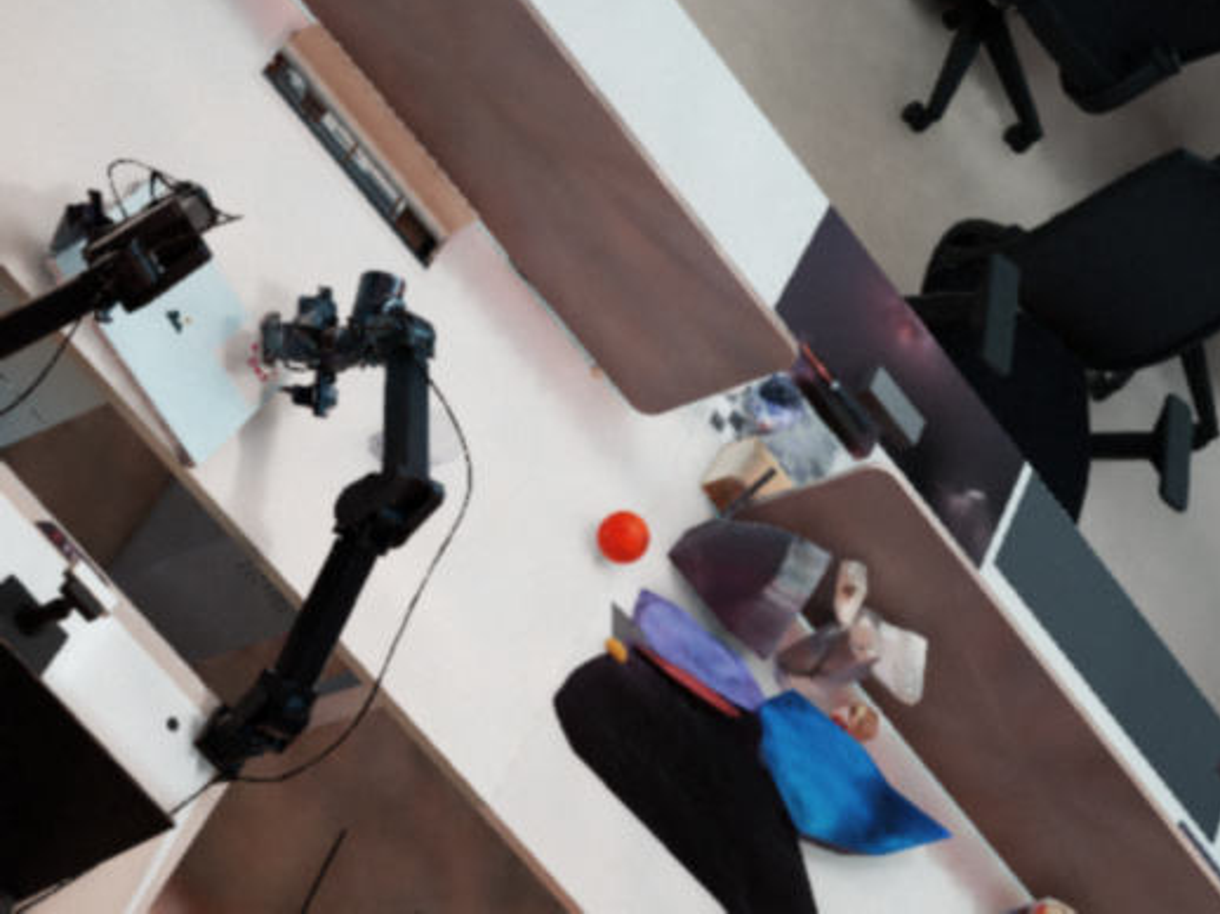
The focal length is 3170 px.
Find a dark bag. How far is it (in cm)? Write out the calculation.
Pixel: (757, 573)
Opposite edges: (720, 513), (800, 611)
Size in pixels = √((800 − 720)² + (611 − 513)²) = 127 px
Real size ≈ 19.5 cm
Distance from the camera = focal length × real size / size in pixels = 3170 × 19.5 / 127 = 486.7 cm
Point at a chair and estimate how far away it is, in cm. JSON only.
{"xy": [992, 354], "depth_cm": 576.0}
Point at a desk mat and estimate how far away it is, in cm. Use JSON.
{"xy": [1096, 641], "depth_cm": 550.5}
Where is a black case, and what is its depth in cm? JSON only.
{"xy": [856, 439], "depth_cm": 509.6}
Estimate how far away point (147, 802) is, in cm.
353.5
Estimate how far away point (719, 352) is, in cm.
457.7
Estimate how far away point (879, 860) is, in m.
4.890
